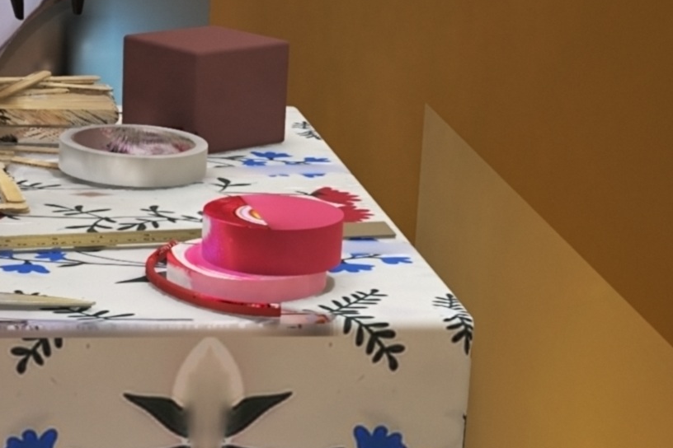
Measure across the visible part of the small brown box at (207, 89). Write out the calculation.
True span ≈ 11.1 cm
Edge pixels: (122, 88), (286, 91)
Span in pixels = √((286 − 122)² + (91 − 88)²) = 164 px
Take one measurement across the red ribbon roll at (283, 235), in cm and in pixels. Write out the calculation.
True span ≈ 7.1 cm
Edge pixels: (202, 232), (342, 238)
Span in pixels = √((342 − 202)² + (238 − 232)²) = 140 px
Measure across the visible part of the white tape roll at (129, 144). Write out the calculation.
True span ≈ 9.2 cm
Edge pixels: (58, 151), (206, 159)
Span in pixels = √((206 − 58)² + (159 − 151)²) = 148 px
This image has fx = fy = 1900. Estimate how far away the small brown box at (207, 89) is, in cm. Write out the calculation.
Depth = focal length × true span / span in pixels = 1900 × 11.1 / 164 = 128.6 cm
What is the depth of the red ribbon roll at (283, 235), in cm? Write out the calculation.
Depth = focal length × true span / span in pixels = 1900 × 7.1 / 140 = 96.4 cm
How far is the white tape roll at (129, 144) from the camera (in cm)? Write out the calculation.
Depth = focal length × true span / span in pixels = 1900 × 9.2 / 148 = 118.1 cm
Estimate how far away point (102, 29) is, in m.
1.596
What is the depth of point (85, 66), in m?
1.599
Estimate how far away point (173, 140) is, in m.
1.228
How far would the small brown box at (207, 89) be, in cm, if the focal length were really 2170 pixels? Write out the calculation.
Depth = focal length × true span / span in pixels = 2170 × 11.1 / 164 = 146.9 cm
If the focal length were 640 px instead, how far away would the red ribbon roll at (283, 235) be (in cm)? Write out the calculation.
Depth = focal length × true span / span in pixels = 640 × 7.1 / 140 = 32.5 cm
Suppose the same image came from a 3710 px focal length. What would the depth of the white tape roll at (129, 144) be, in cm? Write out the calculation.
Depth = focal length × true span / span in pixels = 3710 × 9.2 / 148 = 230.6 cm
